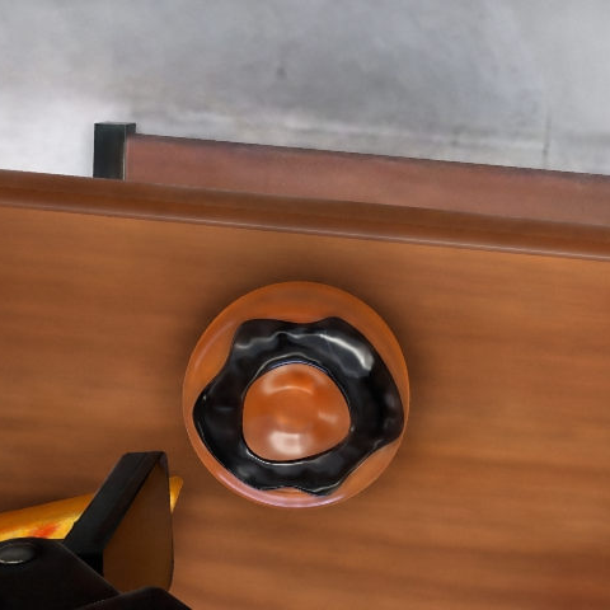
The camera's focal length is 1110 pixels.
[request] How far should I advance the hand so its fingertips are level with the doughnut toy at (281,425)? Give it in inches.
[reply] 4.2 in
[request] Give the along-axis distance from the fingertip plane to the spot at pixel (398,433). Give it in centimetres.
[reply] 10.7 cm
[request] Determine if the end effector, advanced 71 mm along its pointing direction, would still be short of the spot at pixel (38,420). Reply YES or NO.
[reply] YES
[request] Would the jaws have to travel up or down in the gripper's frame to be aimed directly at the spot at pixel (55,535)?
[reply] down
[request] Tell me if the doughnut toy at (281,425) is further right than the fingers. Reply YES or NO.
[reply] NO
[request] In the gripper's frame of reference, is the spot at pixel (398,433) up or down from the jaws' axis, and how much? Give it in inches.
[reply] down 1.1 in
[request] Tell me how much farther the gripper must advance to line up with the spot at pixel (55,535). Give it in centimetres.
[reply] 11.7 cm
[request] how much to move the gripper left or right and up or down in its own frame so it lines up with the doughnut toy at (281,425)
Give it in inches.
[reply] left 1.6 in and down 1.0 in
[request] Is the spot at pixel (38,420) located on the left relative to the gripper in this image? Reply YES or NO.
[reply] YES
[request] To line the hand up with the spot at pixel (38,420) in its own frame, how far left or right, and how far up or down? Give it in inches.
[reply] left 4.4 in and down 1.3 in
